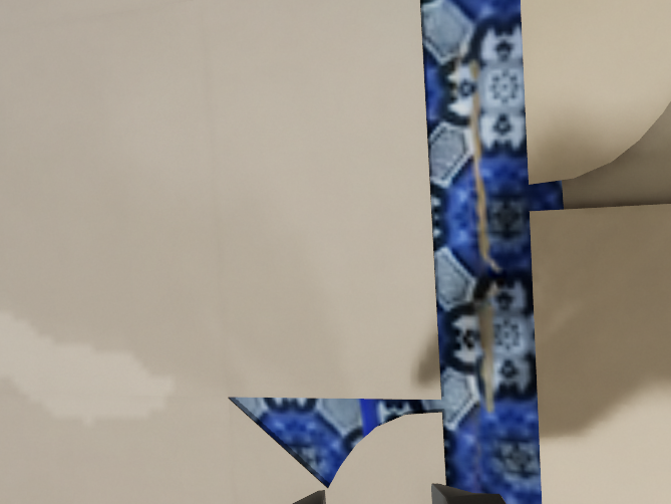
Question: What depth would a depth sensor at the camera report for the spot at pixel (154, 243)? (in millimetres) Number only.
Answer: 299

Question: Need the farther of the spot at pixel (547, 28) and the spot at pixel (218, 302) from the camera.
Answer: spot at pixel (218, 302)

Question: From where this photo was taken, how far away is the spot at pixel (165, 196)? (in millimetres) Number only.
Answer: 297

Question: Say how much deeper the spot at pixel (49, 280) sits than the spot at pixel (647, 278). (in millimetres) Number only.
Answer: 89

